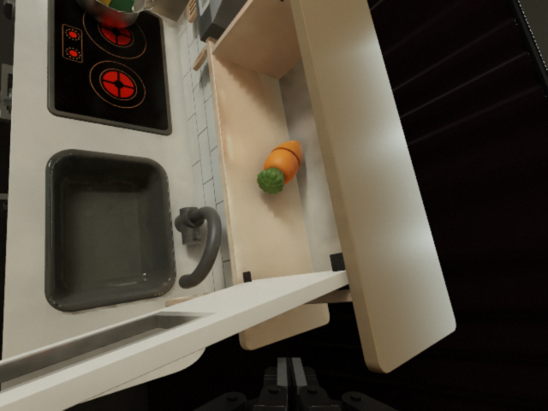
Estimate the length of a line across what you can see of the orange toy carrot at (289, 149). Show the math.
Actual span ≈ 3.0 cm
Edge pixels: (280, 144), (302, 157)
Span in pixels = √((302 − 280)² + (157 − 144)²) = 26 px
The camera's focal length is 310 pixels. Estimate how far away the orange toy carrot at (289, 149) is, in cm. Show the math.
Depth = focal length × actual span ÷ span in pixels = 310 × 3.0 ÷ 26 = 35.8 cm
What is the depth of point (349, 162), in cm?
22.4
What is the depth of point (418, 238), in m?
0.260
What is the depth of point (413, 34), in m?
1.018
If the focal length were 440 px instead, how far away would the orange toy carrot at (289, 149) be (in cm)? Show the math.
Depth = focal length × actual span ÷ span in pixels = 440 × 3.0 ÷ 26 = 50.8 cm
